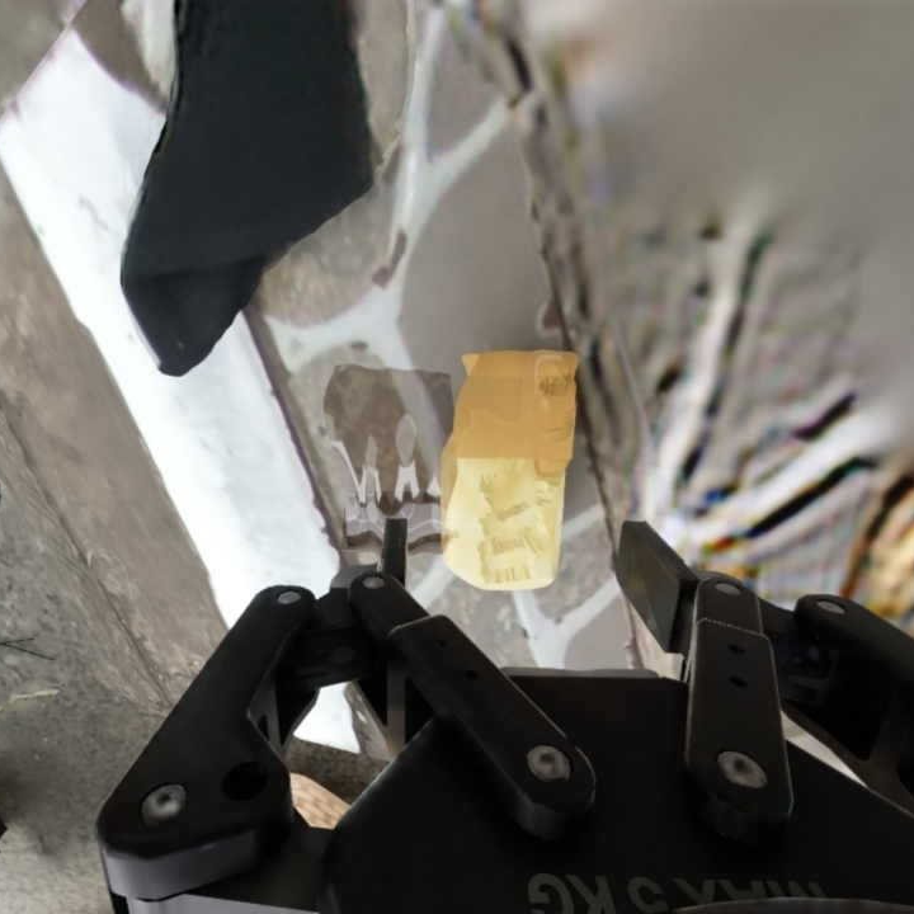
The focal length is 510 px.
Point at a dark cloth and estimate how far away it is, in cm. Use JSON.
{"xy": [269, 118], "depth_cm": 16.7}
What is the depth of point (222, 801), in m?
0.065
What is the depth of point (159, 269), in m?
0.192
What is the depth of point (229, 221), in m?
0.182
